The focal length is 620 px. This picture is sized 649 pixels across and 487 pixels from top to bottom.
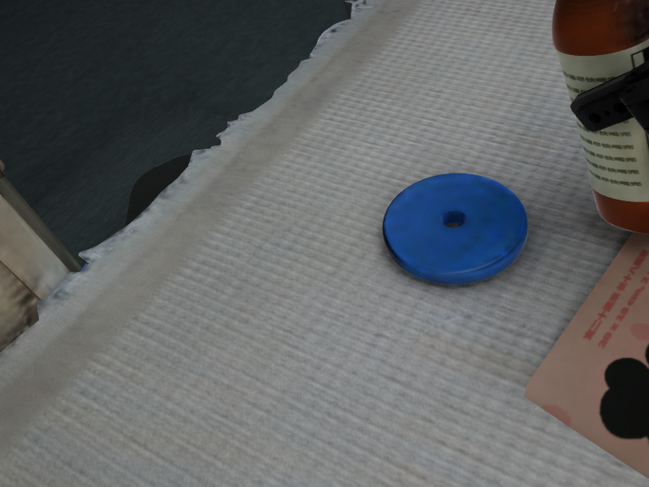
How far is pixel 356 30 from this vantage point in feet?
2.28

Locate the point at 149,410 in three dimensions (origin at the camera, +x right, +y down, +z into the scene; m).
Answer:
(-0.114, 0.109, 0.409)

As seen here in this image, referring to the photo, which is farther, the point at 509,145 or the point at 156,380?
the point at 509,145

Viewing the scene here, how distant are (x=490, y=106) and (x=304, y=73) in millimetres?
201

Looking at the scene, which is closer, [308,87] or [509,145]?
[509,145]

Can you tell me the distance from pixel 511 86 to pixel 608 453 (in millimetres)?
351

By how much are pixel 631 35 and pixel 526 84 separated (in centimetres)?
27.4

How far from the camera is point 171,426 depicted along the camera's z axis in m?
0.40

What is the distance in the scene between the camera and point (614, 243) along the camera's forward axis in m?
0.44

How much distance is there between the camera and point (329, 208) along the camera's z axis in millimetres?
510

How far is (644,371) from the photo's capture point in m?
0.36

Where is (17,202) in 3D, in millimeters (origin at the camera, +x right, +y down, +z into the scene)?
(-233, -31, 472)

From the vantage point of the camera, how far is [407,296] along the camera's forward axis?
0.44 m

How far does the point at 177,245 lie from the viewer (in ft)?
1.68

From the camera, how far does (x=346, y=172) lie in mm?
535

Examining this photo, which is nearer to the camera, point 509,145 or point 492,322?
point 492,322

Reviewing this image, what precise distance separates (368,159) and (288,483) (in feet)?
0.94

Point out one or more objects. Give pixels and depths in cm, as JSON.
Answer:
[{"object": "blue round disc", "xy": [409, 243], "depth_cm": 44.8}]
